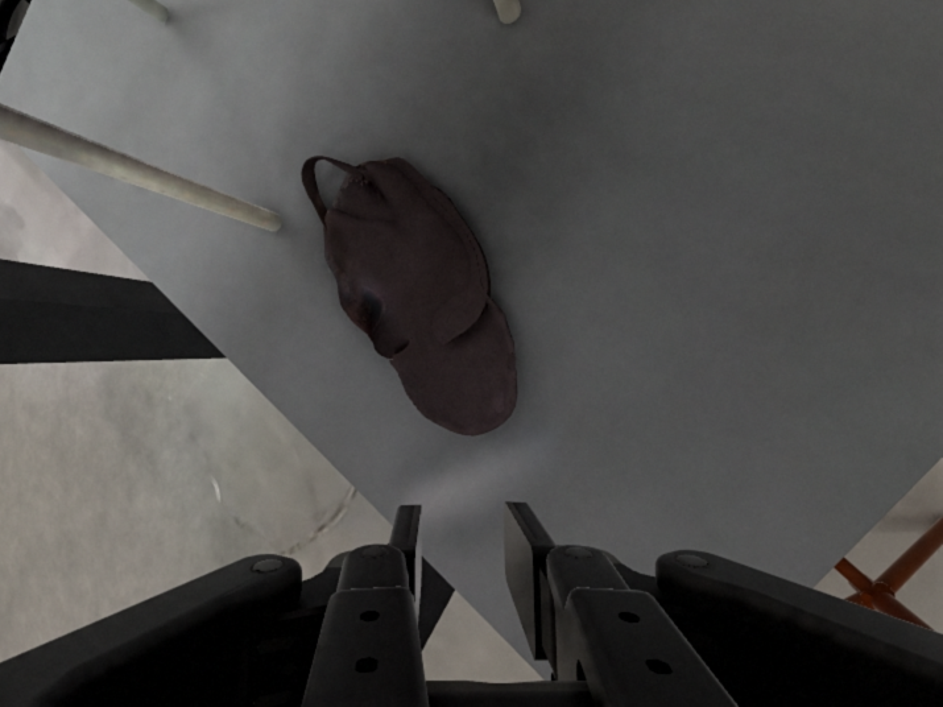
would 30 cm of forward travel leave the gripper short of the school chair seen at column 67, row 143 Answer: no
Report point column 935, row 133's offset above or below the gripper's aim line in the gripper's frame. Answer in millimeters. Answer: Move 215 mm up.
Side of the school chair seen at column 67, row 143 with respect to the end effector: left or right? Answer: Hmm, left.
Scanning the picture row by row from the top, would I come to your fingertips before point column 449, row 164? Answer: No.
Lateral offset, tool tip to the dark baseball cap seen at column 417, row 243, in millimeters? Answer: About 26 mm left.
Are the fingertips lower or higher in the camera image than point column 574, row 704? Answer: In the camera image, the fingertips appear higher than point column 574, row 704.
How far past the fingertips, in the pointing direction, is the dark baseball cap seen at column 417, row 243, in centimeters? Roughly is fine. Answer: 25 cm along the approach axis.
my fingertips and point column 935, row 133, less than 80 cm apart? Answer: yes
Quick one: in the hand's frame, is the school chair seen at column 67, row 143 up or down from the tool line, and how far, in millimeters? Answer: You'd move 211 mm up.
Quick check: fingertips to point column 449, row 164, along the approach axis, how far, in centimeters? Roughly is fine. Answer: I'd say 25 cm.
